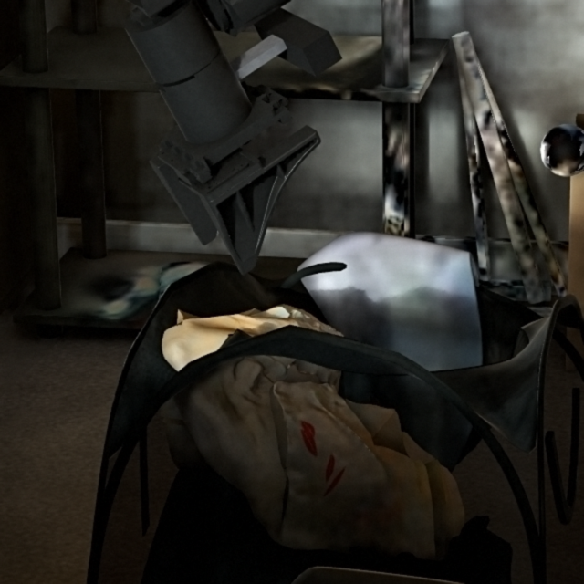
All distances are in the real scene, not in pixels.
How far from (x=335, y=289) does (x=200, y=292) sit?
0.162 m

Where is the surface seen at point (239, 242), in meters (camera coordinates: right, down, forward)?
(-0.040, -0.038, 1.771)

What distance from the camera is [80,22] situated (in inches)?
137.51

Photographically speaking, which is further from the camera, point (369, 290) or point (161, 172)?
point (369, 290)

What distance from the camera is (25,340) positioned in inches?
134.75

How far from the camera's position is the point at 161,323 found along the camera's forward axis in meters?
1.868

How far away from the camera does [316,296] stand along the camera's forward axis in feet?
6.729

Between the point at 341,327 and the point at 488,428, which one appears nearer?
the point at 488,428

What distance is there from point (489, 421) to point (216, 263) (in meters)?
0.328

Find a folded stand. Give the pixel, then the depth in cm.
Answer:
(502,157), 344.0 cm

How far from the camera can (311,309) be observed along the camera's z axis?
6.754ft

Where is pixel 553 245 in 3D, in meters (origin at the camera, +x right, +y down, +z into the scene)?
(0.398, -0.072, 3.529)

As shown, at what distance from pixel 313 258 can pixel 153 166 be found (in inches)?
10.69

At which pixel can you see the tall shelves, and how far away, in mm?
(72,62), 3344 mm

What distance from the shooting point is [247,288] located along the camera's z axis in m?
2.012

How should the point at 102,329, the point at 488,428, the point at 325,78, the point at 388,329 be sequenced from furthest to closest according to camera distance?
1. the point at 102,329
2. the point at 325,78
3. the point at 388,329
4. the point at 488,428

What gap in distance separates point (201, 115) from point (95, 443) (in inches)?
54.17

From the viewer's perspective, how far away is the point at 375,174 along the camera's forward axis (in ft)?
11.693

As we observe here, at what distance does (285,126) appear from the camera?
3.566 metres
